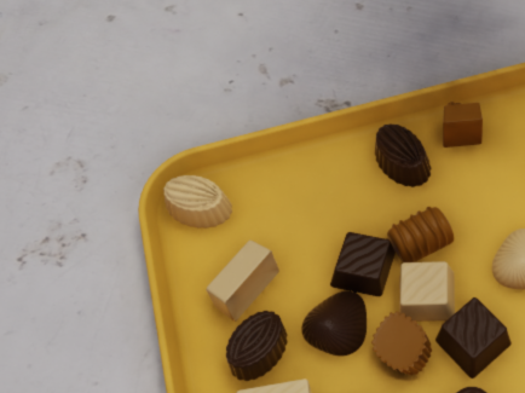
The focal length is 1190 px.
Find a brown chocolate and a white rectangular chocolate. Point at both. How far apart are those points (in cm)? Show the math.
Brown chocolate: at (463, 120), depth ≈ 63.3 cm
White rectangular chocolate: at (244, 265), depth ≈ 59.5 cm
Offset in the image plane ≈ 13.3 cm
Depth offset = 63.3 − 59.5 = 3.8 cm
Total distance = √(offset in the image plane² + depth offset²) = √(13.3² + 3.8²) = 13.8 cm
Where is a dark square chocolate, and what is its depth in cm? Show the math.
Location: (361, 269)
Edge pixels: (355, 292), (372, 236)
Size in the image = √((372 − 355)² + (292 − 236)²) = 59 px
Real size ≈ 2.9 cm
Distance = focal length × real size ÷ size in the image = 1190 × 2.9 ÷ 59 = 58.5 cm
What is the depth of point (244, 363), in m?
0.566
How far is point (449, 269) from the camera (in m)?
0.595
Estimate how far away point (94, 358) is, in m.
0.597
